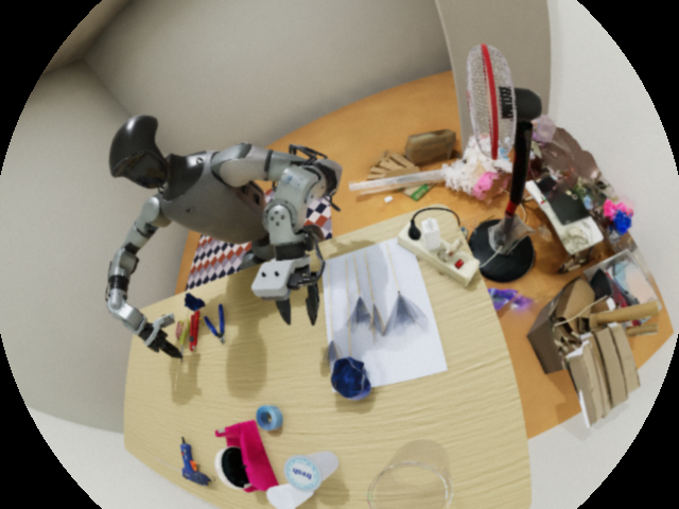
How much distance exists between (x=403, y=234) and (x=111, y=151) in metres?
0.617

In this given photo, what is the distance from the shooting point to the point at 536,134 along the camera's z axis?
1019 mm

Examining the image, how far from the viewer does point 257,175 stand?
43.9 cm

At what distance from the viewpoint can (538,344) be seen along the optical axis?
2.456ft

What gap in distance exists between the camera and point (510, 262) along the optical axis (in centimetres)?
102.7

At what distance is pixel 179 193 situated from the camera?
1.428ft

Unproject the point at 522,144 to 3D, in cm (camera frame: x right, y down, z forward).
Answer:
(61.4, -36.8, 58.1)

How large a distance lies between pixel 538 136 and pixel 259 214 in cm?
165.4

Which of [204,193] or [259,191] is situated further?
[259,191]

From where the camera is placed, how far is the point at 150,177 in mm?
350

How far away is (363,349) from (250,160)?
1.398 feet

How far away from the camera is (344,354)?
0.451 meters

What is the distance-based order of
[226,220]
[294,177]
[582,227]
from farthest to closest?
[582,227] > [226,220] > [294,177]

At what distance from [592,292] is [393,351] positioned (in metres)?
0.935

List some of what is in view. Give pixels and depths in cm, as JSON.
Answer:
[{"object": "standing fan", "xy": [484, 235], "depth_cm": 116.7}, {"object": "sealed plastic cup", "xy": [311, 476], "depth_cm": 25.8}, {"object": "pink tape dispenser", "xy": [249, 442], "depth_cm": 37.2}, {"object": "clear jar", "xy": [403, 457], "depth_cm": 22.5}, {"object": "dark blue artificial flower", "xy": [352, 380], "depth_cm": 35.4}, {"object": "carton", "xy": [593, 325], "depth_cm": 48.3}]

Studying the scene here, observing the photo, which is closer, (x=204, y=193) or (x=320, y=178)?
(x=320, y=178)

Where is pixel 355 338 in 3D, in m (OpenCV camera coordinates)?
(0.033, 0.169, 0.460)

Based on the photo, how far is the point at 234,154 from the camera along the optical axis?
0.416m
